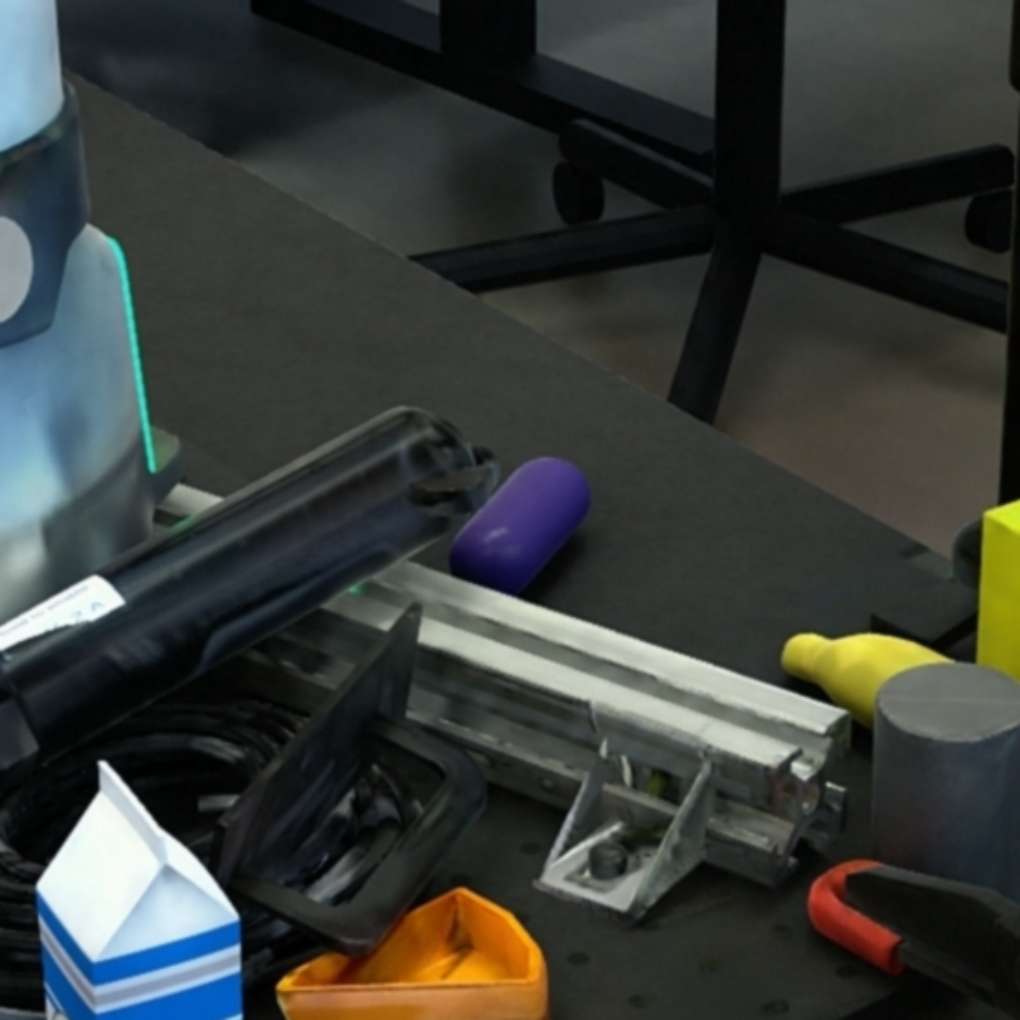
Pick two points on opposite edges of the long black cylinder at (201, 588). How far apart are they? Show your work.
Real size ~ 4.1 cm
Edge pixels: (167, 529), (239, 652)
Apparent size = sqrt((239 - 167)**2 + (652 - 529)**2) = 143 px
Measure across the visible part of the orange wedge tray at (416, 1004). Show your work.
Real size ~ 6.8 cm
Edge pixels: (283, 978), (545, 969)
Apparent size = sqrt((545 - 283)**2 + (978 - 969)**2) = 262 px
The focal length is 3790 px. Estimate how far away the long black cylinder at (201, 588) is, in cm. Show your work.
Depth = focal length * real size / apparent size = 3790 * 4.1 / 143 = 108.7 cm
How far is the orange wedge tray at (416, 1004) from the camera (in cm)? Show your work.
Depth = focal length * real size / apparent size = 3790 * 6.8 / 262 = 98.4 cm
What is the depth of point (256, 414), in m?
1.36
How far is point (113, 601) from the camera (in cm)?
106.8
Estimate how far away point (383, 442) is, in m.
1.11
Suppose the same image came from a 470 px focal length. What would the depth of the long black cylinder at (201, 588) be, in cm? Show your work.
Depth = focal length * real size / apparent size = 470 * 4.1 / 143 = 13.5 cm
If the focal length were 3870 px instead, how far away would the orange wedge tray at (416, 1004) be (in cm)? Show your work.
Depth = focal length * real size / apparent size = 3870 * 6.8 / 262 = 100.4 cm
